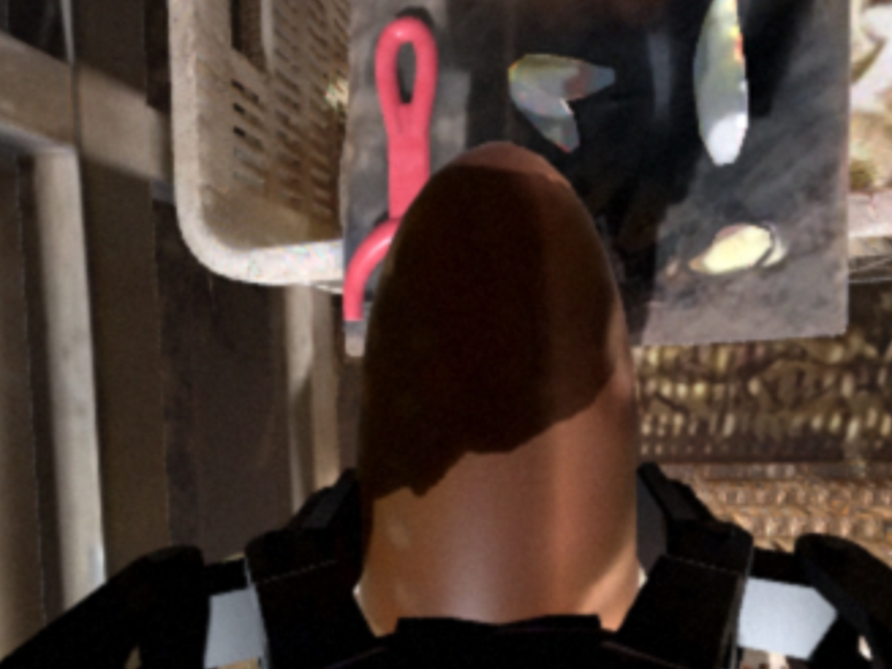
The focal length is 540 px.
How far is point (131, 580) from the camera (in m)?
0.09
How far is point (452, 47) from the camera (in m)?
0.25
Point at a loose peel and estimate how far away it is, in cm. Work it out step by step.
Position in the image: (713, 44)
Endpoints: (712, 2), (727, 162)
Apparent span = √((727 - 712)² + (162 - 2)²) = 161 px
Physical span ≈ 6.5 cm
Distance = focal length × physical span / apparent span = 540 × 6.5 / 161 = 21.8 cm
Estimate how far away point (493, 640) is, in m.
0.08
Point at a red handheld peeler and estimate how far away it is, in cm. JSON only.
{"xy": [406, 28], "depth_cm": 24.2}
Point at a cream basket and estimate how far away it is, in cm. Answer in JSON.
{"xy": [240, 218], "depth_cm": 31.9}
